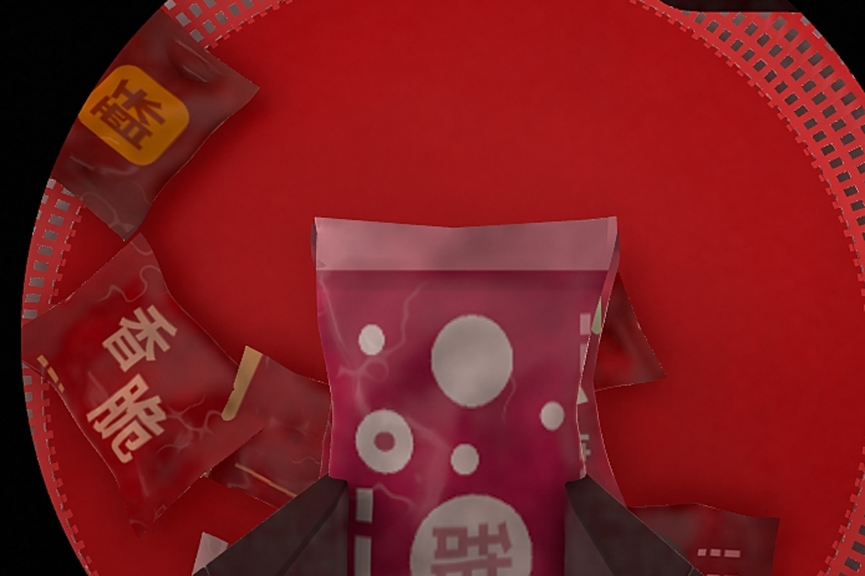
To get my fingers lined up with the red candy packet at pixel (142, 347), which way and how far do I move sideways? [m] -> 0.081 to the left
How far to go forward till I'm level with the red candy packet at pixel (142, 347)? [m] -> 0.055
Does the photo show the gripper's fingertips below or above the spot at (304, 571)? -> above
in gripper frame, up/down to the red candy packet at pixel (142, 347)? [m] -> 0.006 up
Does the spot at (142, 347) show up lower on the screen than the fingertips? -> no
